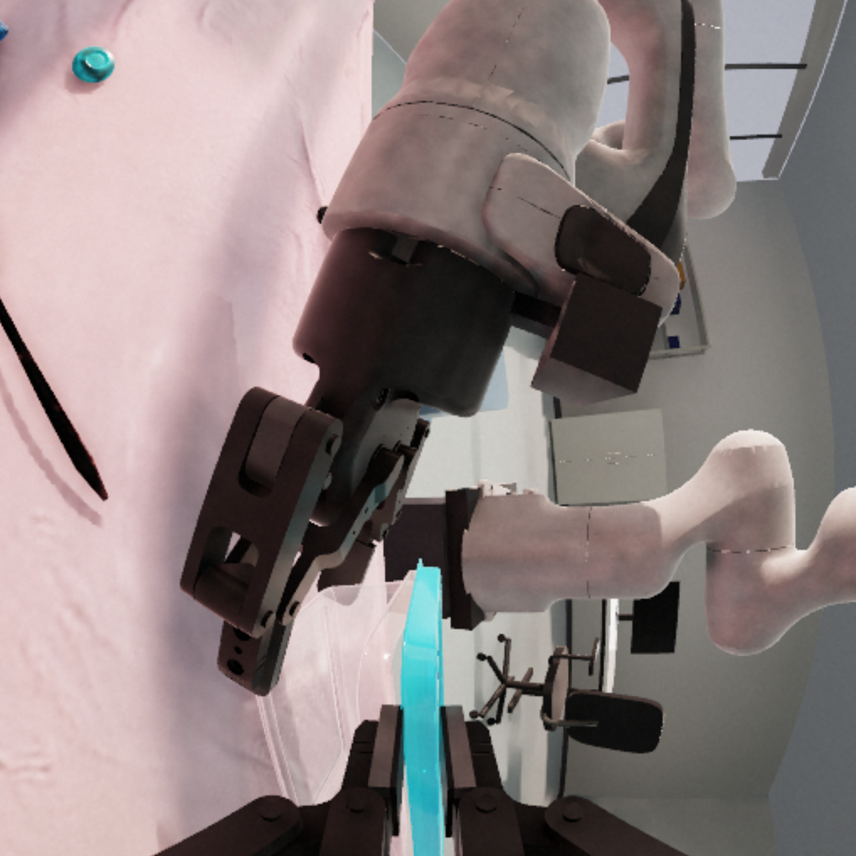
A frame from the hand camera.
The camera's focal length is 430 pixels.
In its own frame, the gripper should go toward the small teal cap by 0.191 meters left and 0.313 meters up.
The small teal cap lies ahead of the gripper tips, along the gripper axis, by 0.046 meters.
